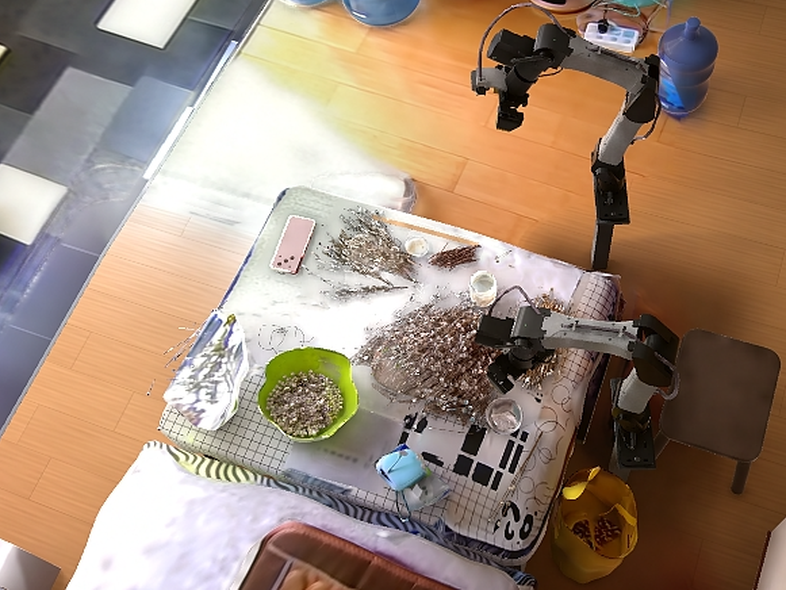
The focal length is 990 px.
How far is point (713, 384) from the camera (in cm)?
240.9
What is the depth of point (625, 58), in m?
2.071
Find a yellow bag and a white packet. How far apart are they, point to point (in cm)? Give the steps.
Yellow bag: pixel (606, 527), depth ~ 239.7 cm
White packet: pixel (210, 406), depth ~ 225.3 cm
Offset across the image ~ 97.9 cm
Depth offset = 239.7 - 225.3 = 14.4 cm
Distance = sqrt(offset across the image**2 + depth offset**2) = sqrt(97.9**2 + 14.4**2) = 99.0 cm
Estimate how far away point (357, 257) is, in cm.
248.1
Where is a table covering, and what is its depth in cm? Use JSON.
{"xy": [347, 333], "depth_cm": 239.5}
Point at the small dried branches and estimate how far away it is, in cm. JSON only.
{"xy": [355, 248], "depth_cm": 249.0}
